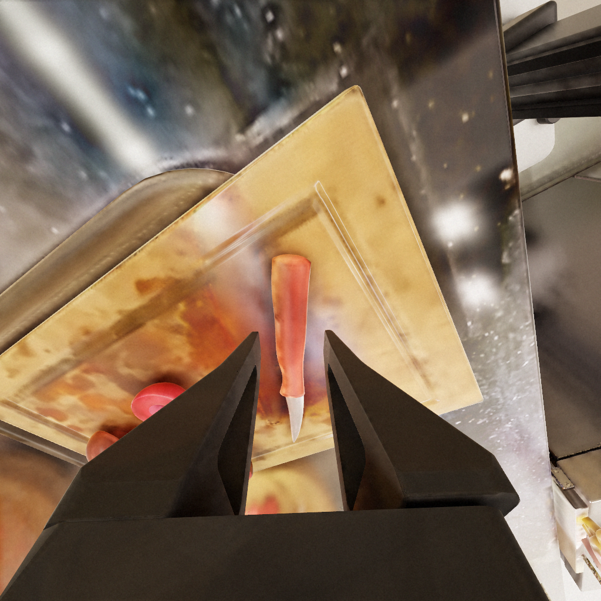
### The spot at pixel (44, 515) is how far from the camera? Spell it out.
One hundred ninety-two millimetres

### Camera-to-spot at pixel (94, 99) range? Spell it out.
One hundred eleven millimetres

### How far does the camera sit from the spot at pixel (14, 153)? Spell it out.
One hundred twenty millimetres

### Let me know the depth of the spot at pixel (94, 163). Spell it out.
One hundred twenty-three millimetres

### Distance from camera: which is greater, the spot at pixel (310, 241) or the spot at pixel (255, 320)?
The spot at pixel (255, 320)

### Not the pixel distance, the real one: how far is the spot at pixel (255, 320) from the spot at pixel (94, 99)? Spell it out.
One hundred sixteen millimetres

### what depth is the spot at pixel (331, 308) at
Spell it out.
One hundred twenty-eight millimetres

